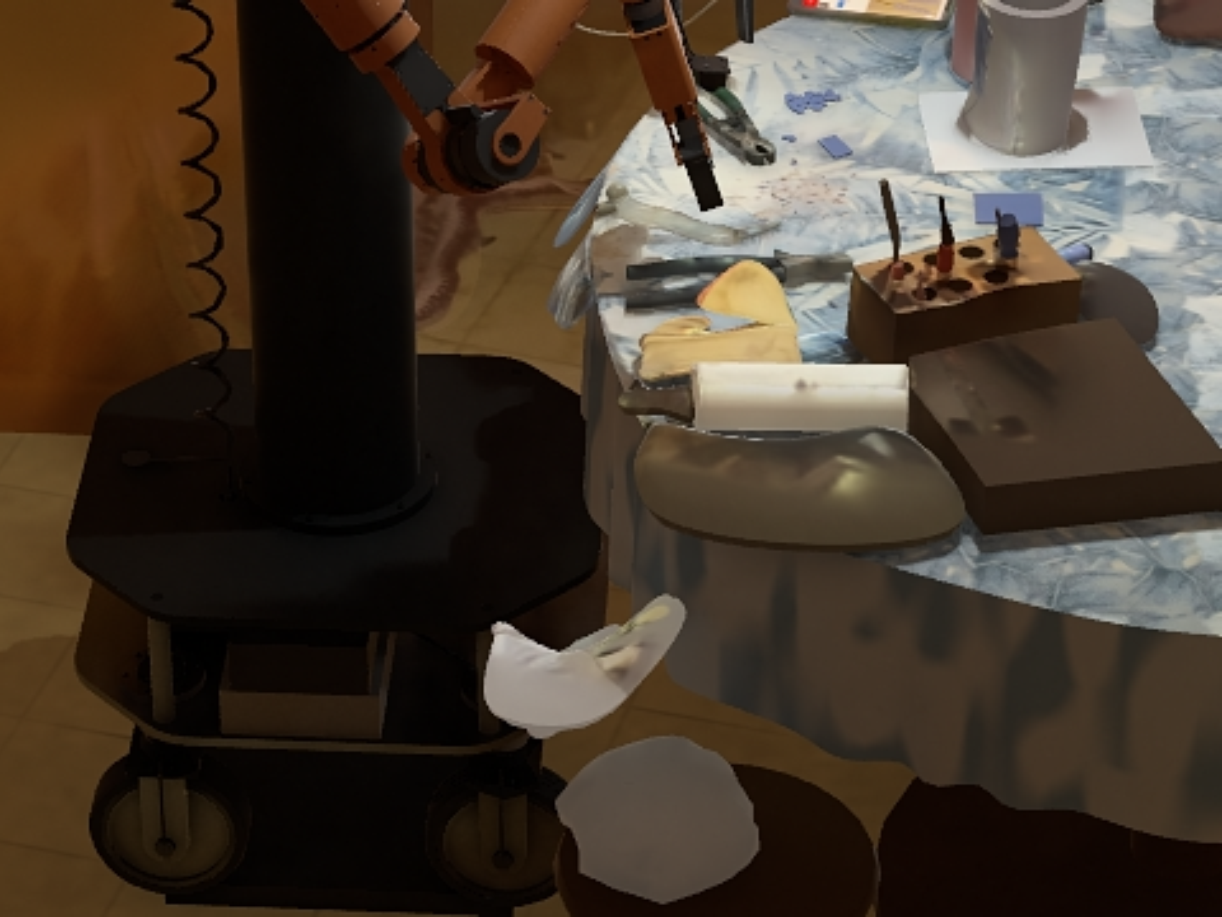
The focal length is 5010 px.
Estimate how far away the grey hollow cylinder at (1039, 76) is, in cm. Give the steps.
Physical span ≈ 9.4 cm
Edges: (975, 66), (1076, 82)
Span in pixels = √((1076 - 975)² + (82 - 66)²) = 102 px
Depth = focal length × physical span / span in pixels = 5010 × 9.4 / 102 = 461.7 cm
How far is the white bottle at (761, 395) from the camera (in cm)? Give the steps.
Physical span ≈ 24.3 cm
Edges: (621, 394), (905, 398)
Span in pixels = √((905 - 621)² + (398 - 394)²) = 284 px
Depth = focal length × physical span / span in pixels = 5010 × 24.3 / 284 = 428.7 cm
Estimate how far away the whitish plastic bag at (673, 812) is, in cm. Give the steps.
Physical span ≈ 15.0 cm
Edges: (580, 850), (740, 786)
Span in pixels = √((740 - 580)² + (850 - 786)²) = 172 px
Depth = focal length × physical span / span in pixels = 5010 × 15.0 / 172 = 436.9 cm
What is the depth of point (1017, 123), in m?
4.64
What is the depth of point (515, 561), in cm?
472.7
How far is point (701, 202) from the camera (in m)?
4.46
